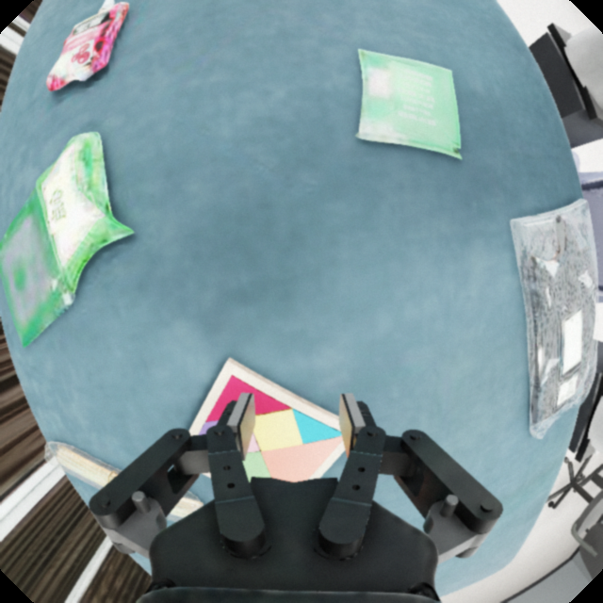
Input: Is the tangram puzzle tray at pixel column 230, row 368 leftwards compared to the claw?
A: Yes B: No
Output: A
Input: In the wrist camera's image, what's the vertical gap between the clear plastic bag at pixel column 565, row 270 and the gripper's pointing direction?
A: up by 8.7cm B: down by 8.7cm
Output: A
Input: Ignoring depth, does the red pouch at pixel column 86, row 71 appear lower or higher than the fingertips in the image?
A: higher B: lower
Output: A
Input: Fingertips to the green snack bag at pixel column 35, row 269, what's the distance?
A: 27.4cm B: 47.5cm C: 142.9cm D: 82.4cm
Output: A
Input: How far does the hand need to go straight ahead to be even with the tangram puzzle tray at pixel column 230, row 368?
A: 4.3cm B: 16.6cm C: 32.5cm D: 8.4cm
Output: A
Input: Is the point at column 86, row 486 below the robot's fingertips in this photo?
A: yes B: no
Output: A
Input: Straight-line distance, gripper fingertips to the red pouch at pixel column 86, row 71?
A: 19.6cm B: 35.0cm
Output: B
